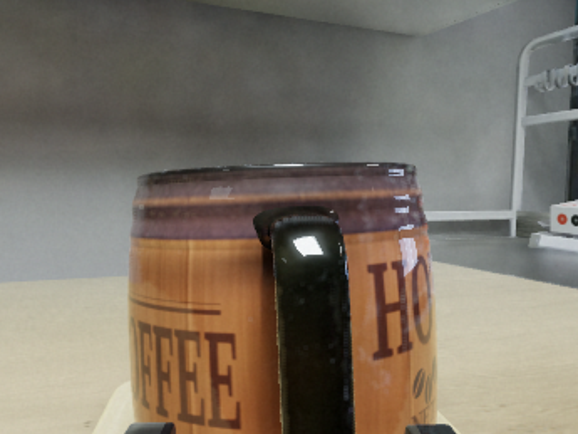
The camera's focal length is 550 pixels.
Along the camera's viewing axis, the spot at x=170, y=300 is 13.4 cm out.
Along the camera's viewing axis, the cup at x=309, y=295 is 10.0 cm out.
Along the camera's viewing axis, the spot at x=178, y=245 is 13.3 cm out.
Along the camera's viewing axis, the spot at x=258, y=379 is 12.6 cm out.
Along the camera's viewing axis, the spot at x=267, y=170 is 12.9 cm out.
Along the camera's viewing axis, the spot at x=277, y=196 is 12.8 cm out.
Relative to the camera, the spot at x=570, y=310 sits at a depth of 50.3 cm.
